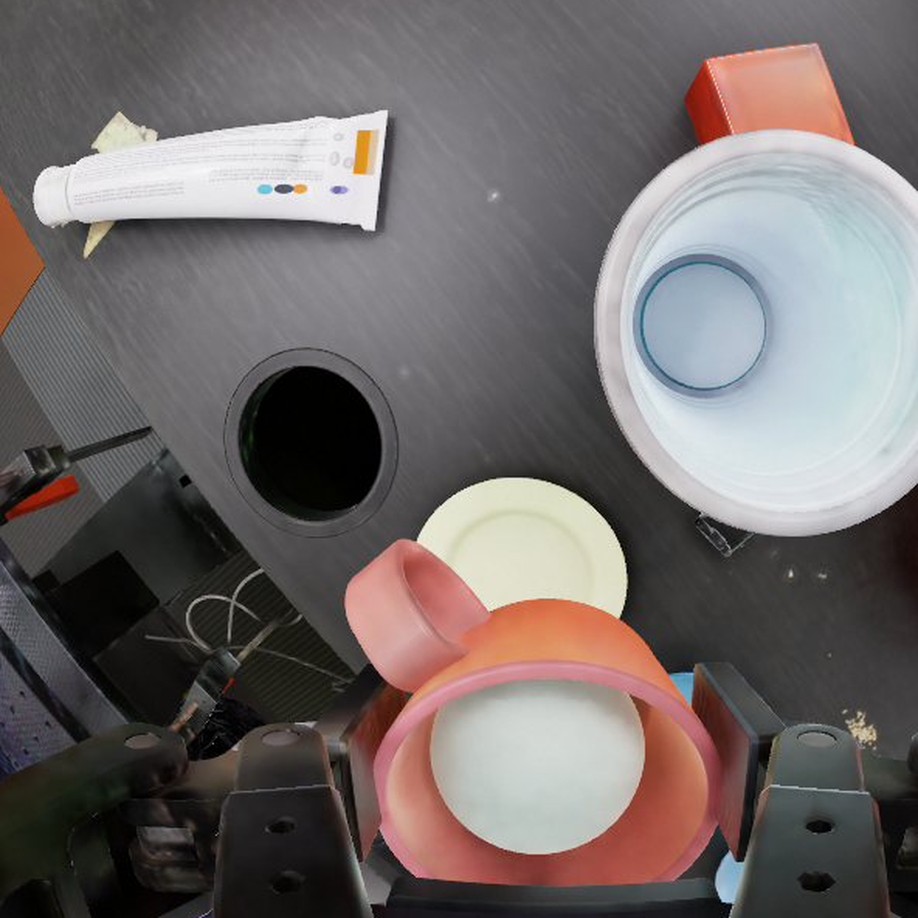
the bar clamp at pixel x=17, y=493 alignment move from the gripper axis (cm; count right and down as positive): -34.8, -3.4
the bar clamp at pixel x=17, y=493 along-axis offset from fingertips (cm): 20.5
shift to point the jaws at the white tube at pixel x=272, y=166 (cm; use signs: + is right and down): -11.4, -17.4
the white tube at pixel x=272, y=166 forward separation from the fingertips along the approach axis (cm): 11.4
